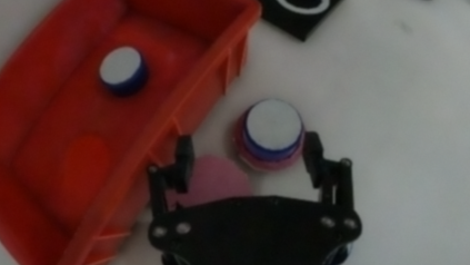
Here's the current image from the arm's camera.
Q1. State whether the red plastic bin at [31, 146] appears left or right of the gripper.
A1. Easy: left.

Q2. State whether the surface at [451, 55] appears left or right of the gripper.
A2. Easy: right.

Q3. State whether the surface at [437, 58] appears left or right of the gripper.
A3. Easy: right.

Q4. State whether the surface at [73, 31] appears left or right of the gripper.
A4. Easy: left.

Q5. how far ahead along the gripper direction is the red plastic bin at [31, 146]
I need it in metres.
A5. Around 0.042 m forward.

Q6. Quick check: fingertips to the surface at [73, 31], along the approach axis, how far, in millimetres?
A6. Close to 115 mm.

